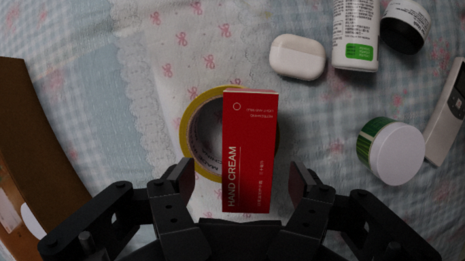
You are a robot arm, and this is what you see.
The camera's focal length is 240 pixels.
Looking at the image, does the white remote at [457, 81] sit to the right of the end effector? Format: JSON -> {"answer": true}
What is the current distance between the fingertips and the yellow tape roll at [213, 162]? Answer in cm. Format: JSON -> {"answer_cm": 9.5}
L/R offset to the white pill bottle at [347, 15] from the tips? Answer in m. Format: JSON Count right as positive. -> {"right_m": 0.097}
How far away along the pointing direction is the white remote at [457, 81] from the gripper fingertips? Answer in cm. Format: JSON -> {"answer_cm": 8.9}
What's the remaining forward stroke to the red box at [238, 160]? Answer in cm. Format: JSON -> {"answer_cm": 2.8}
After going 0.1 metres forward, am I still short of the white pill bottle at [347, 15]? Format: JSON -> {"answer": false}
